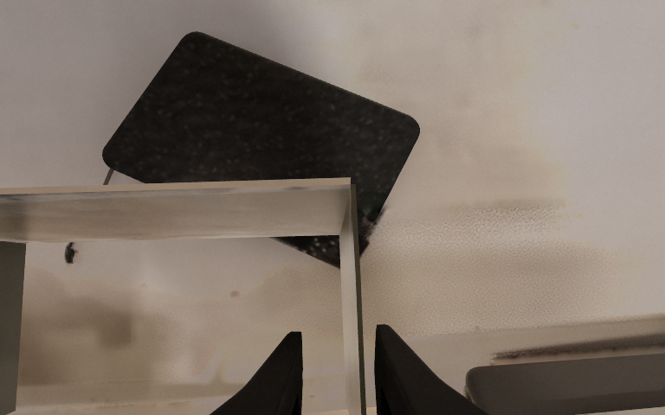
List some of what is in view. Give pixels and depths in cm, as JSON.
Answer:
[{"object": "bent grey metal cover", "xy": [144, 213], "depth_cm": 14.4}]

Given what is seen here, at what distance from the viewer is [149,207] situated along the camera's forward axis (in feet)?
0.428

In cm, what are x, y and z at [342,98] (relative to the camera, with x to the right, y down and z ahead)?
(0.9, -9.6, 45.1)

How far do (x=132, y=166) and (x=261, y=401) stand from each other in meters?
0.418

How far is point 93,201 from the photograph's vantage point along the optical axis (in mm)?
119

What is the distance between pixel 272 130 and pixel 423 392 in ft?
1.294

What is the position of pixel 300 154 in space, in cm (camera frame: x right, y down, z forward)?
(-3.0, -4.9, 46.9)

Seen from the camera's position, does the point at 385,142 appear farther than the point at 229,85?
Yes

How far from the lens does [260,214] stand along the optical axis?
15.3 cm

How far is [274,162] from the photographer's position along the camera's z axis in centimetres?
46.9

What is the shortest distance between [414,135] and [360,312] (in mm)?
386

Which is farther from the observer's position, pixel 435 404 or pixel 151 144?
pixel 151 144

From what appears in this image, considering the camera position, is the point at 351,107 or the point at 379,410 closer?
the point at 379,410

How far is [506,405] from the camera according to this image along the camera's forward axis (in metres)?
0.307

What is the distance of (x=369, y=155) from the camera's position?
1.559 ft

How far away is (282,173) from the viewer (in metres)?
0.475

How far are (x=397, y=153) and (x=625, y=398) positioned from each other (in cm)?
26.4

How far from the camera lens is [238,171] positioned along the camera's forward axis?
47.0 cm
